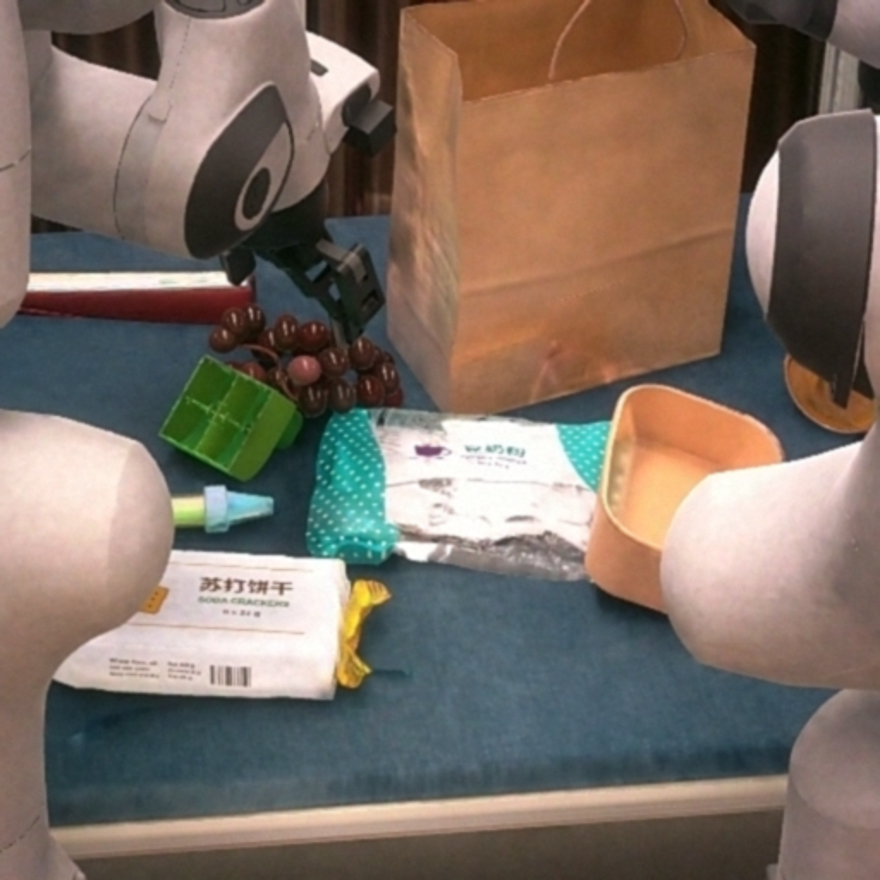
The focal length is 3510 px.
A grasp on the green holder requires a jaw opening of about 0.08 metres.
The green holder has a depth from the camera of 2.33 metres.
